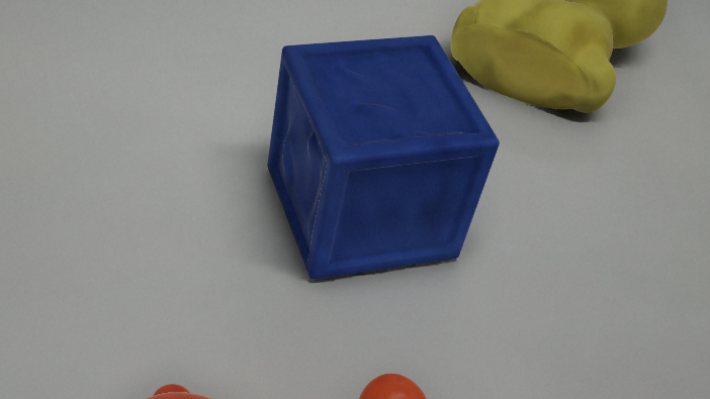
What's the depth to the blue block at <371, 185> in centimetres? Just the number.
29.4
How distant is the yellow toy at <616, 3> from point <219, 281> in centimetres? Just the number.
20.2
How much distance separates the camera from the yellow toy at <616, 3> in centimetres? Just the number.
40.2
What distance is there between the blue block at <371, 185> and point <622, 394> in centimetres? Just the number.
10.2
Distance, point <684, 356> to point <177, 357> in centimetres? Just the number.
16.2
